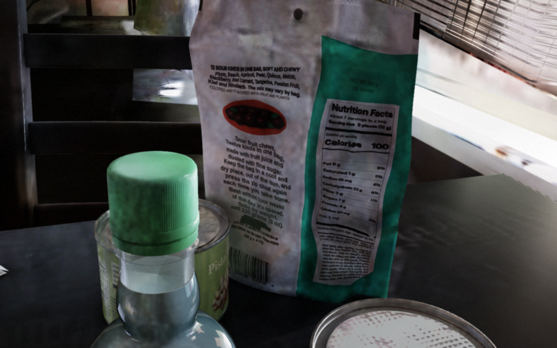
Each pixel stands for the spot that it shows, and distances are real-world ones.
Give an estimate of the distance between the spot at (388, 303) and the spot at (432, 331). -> 2.8 cm
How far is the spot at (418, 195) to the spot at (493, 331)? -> 21.8 cm
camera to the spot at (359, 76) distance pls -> 32.4 cm
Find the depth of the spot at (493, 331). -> 37.0 cm
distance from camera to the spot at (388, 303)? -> 29.1 cm
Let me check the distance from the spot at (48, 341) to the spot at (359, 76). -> 24.5 cm
